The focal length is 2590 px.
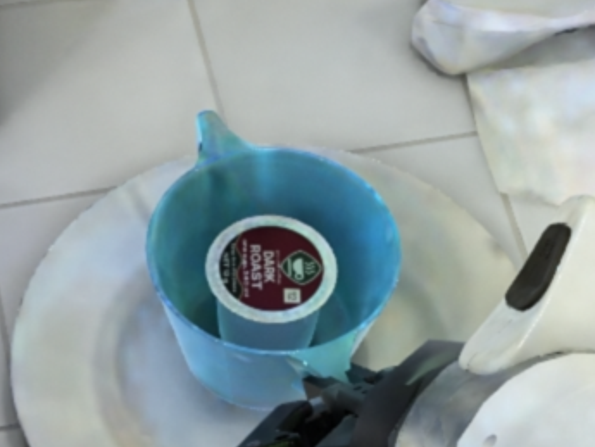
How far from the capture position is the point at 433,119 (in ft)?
3.779

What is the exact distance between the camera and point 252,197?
1.036 metres

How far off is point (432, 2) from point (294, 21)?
0.069 m

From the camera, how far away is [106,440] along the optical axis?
3.363 ft

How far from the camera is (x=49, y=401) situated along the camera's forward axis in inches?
40.53

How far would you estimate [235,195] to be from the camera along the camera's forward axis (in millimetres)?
1033

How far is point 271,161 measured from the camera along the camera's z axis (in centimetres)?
102.5

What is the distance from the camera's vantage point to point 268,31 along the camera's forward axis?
117.9 centimetres

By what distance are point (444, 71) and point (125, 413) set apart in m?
0.232

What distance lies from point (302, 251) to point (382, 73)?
0.588ft

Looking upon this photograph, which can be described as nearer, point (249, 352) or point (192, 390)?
point (249, 352)

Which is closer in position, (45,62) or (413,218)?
(413,218)

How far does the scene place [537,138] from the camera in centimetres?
114.3

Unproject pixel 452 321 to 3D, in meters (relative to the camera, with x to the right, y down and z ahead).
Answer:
(0.064, 0.041, 1.066)

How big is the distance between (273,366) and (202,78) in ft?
0.725

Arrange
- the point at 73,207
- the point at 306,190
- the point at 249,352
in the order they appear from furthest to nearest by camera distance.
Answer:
the point at 73,207, the point at 306,190, the point at 249,352

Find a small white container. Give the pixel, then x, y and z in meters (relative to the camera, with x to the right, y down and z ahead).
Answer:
(254, 289), at (-0.017, 0.025, 0.998)

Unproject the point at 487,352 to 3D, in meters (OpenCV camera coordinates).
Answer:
(0.057, 0.039, 0.772)
